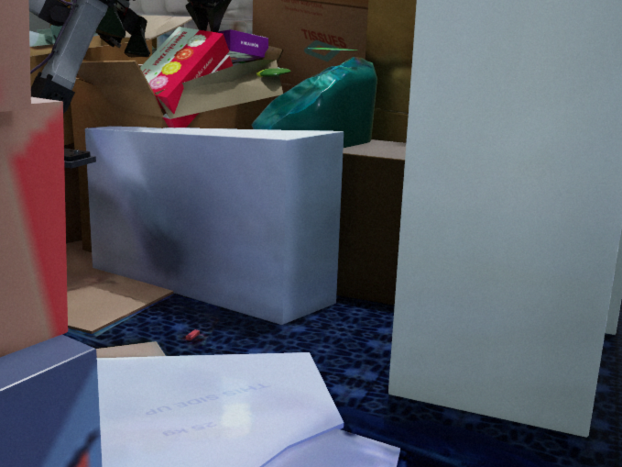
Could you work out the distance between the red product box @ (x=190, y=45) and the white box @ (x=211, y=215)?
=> 44 cm
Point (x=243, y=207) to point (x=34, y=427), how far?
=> 85 cm
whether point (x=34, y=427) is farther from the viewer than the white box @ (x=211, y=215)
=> no
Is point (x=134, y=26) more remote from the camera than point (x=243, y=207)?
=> yes
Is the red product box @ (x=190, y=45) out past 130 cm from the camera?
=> yes
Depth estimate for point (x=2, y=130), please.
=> 73 cm
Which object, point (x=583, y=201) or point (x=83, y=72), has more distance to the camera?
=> point (x=83, y=72)
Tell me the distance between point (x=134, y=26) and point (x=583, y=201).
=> 121 cm
